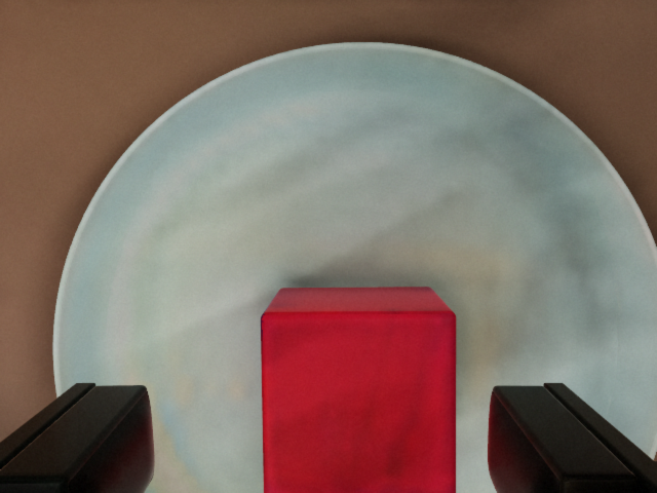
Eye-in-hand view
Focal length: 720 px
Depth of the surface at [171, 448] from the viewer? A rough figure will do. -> 24 centimetres.
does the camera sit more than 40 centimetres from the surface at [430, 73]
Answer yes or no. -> No.
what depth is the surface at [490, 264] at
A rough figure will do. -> 23 centimetres.
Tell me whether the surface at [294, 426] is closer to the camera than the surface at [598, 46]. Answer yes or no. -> Yes.
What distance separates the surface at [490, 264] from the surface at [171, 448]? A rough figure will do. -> 12 centimetres.
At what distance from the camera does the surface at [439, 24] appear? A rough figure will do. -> 23 centimetres.
